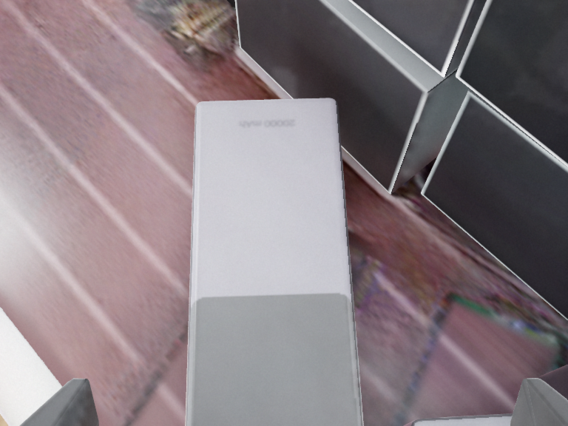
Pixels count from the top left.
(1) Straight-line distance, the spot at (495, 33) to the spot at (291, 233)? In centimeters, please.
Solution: Approximately 8.4 centimeters.
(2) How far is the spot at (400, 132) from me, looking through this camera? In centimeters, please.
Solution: About 22.0 centimeters.
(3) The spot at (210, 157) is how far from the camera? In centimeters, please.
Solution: About 20.9 centimeters.
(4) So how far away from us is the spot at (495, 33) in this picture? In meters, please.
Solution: Estimated at 0.168 meters.
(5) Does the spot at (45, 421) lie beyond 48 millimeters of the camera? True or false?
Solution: true
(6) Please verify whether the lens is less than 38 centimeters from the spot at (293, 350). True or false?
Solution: true
